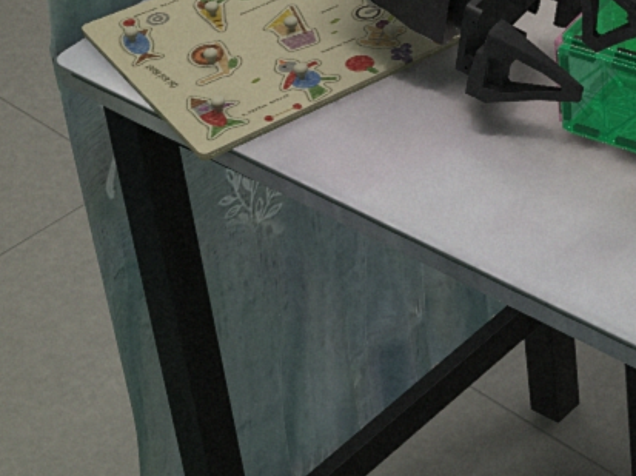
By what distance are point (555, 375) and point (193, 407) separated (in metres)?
0.57

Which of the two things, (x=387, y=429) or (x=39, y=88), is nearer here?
(x=387, y=429)

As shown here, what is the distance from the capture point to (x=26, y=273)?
2.92 metres

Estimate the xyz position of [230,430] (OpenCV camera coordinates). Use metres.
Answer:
(-0.079, 0.174, 2.142)

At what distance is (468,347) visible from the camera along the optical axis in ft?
7.96

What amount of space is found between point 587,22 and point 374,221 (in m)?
0.21

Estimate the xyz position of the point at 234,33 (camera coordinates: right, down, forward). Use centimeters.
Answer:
(-6.7, -16.5, 189.9)

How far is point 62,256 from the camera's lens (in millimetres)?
2934

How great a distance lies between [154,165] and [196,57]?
111mm

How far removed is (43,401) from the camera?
2723 mm

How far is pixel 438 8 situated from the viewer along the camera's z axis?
1.75 meters

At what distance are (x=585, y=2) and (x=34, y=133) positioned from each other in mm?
1624

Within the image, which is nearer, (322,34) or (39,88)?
(322,34)

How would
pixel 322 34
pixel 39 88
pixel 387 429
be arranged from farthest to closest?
pixel 39 88, pixel 387 429, pixel 322 34

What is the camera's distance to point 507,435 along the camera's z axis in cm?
257.9

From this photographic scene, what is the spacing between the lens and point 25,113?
3.20 meters

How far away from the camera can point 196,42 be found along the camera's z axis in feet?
6.22
